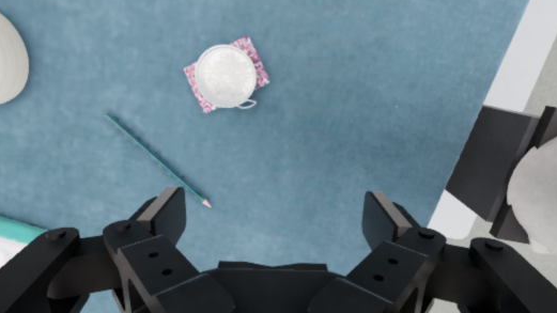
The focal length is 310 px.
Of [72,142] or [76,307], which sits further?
[72,142]

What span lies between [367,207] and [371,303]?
0.280 feet

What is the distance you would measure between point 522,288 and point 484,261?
1.2 centimetres

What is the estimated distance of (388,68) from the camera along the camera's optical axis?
36.0 centimetres

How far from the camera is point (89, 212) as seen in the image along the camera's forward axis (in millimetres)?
412

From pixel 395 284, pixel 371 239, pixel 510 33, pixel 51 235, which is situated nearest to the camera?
pixel 395 284

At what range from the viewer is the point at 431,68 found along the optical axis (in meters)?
0.36

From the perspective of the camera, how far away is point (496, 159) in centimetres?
42.0

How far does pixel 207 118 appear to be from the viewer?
376 millimetres

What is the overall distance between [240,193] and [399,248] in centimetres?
32.9

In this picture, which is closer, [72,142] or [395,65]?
[395,65]

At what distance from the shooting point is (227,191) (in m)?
0.40

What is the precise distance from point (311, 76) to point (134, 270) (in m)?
0.32

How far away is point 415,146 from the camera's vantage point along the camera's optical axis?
38.6cm

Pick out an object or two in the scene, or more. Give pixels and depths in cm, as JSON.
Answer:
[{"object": "pencil", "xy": [179, 177], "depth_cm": 39.1}]

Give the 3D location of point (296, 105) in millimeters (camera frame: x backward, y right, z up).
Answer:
(-372, 21, 60)

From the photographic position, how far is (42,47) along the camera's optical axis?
35.3cm

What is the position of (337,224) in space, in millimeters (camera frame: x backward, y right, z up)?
(-417, 78, -91)
